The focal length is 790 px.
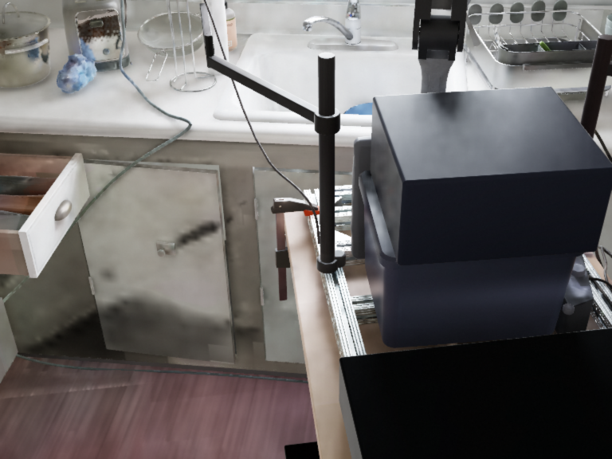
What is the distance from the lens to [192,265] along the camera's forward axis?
7.023ft

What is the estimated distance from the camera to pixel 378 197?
1.324m

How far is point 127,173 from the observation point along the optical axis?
200.1cm

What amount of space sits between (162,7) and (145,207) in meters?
0.708

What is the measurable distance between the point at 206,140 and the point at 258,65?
1.301 feet

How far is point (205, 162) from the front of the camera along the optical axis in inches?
77.66

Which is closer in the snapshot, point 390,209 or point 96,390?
point 390,209

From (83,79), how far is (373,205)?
108.3cm

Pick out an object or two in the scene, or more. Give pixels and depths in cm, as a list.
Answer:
- steel pot (18, 56): 204.0 cm
- sieve (158, 28): 233.1 cm
- basket (528, 53): 187.0 cm

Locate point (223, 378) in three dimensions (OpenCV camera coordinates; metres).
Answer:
(-0.258, 0.464, 2.474)

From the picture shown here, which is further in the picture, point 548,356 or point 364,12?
point 364,12

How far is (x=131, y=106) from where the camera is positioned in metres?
2.004

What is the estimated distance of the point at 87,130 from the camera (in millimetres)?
1935

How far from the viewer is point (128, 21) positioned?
2.440m

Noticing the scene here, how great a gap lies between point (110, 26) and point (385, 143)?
1.183 meters

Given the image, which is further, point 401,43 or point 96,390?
point 96,390

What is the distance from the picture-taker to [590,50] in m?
1.880

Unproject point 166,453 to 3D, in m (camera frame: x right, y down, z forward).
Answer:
(-0.393, 0.634, 2.236)
